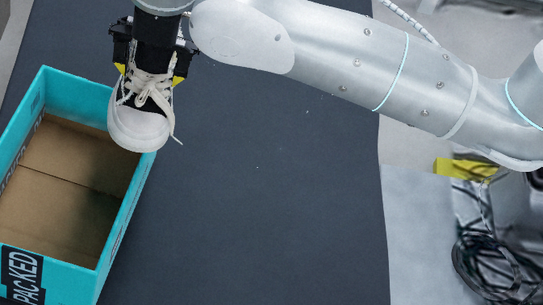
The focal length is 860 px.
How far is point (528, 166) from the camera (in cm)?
103.2
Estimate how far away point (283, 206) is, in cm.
153.6
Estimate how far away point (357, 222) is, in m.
1.54
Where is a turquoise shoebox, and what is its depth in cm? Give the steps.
Pixel: (64, 230)
Opposite edges: (8, 299), (96, 82)
Span in the image = sqrt((96 - 8)**2 + (299 - 82)**2) = 234 px
True span ~ 37.9 cm
Depth = focal length * true span / span in the image = 860 * 37.9 / 234 = 139.3 cm
